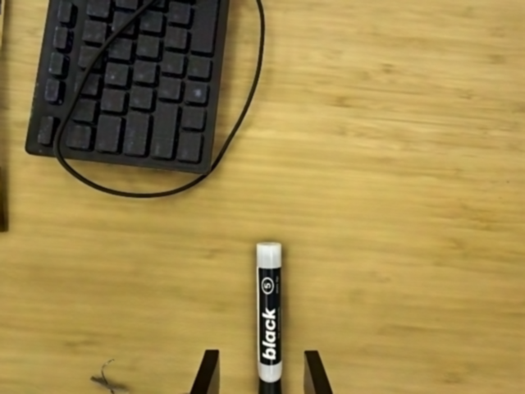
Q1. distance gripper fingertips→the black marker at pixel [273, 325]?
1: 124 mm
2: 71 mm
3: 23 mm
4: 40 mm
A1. 4

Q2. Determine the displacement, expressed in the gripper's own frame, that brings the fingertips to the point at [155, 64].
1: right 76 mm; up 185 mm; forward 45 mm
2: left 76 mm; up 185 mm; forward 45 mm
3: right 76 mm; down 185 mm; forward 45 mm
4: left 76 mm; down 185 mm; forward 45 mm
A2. 2

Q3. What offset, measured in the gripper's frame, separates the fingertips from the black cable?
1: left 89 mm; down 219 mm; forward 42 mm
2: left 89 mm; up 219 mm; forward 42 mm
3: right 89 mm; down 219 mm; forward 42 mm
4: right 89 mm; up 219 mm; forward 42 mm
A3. 2

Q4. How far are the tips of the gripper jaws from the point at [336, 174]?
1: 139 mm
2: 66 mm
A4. 1

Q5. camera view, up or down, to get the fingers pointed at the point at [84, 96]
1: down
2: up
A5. 2

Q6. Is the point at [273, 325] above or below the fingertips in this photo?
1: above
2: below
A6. 1

